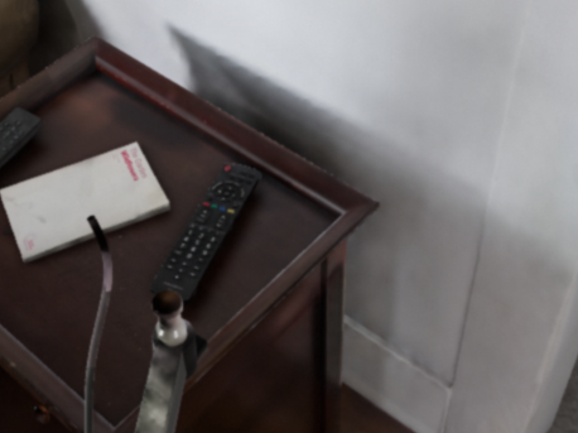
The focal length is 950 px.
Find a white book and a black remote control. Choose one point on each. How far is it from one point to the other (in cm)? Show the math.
White book: at (80, 191), depth ≈ 118.5 cm
Black remote control: at (230, 179), depth ≈ 115.2 cm
Offset in the image plane ≈ 18.8 cm
Depth offset = 118.5 − 115.2 = 3.3 cm
Distance = √(offset in the image plane² + depth offset²) = √(18.8² + 3.3²) = 19.1 cm
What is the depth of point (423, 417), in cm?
158.9
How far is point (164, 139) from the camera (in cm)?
124.4
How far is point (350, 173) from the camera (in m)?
1.321
